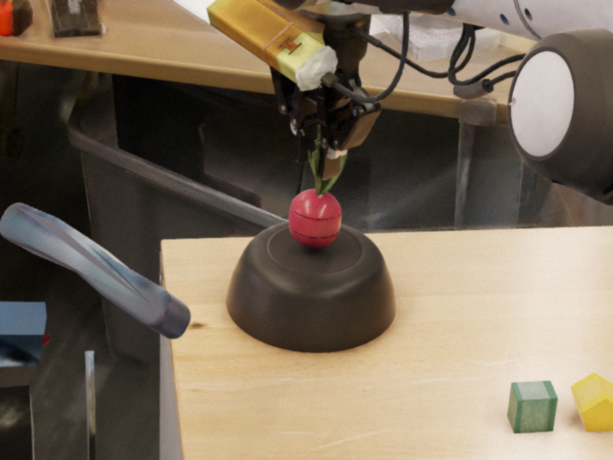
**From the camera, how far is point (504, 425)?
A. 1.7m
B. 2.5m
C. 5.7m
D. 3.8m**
A.

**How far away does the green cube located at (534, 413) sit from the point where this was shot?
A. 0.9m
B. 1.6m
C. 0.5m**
B.

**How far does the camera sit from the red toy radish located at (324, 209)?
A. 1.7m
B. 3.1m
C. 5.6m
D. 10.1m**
A.

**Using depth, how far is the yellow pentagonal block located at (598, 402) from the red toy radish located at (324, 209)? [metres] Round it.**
0.3m

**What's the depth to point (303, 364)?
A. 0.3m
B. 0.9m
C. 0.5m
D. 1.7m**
D.

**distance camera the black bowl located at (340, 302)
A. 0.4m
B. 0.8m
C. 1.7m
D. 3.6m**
C.

